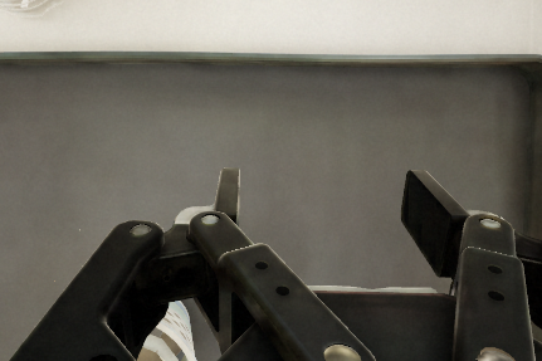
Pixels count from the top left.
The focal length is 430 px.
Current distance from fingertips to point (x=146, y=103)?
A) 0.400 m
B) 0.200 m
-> B
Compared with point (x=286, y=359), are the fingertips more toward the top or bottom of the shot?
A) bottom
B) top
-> B
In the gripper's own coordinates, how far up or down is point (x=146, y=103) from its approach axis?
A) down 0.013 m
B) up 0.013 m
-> A
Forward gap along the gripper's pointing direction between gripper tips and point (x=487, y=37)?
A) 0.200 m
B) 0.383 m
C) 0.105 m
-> A
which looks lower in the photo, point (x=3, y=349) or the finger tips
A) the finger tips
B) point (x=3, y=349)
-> B
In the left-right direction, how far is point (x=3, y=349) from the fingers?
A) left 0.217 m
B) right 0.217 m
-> A
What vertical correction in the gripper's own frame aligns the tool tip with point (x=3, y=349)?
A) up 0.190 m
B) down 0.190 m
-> B
